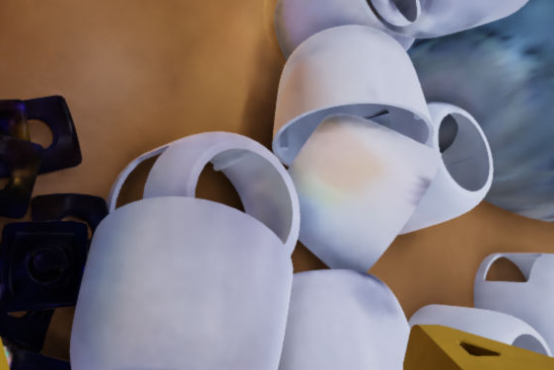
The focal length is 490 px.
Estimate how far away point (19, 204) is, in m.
0.166
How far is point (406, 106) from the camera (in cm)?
18.7
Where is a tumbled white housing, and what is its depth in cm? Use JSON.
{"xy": [340, 185], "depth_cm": 18.2}
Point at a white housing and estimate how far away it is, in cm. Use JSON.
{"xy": [222, 329], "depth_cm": 12.1}
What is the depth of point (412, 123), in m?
0.224
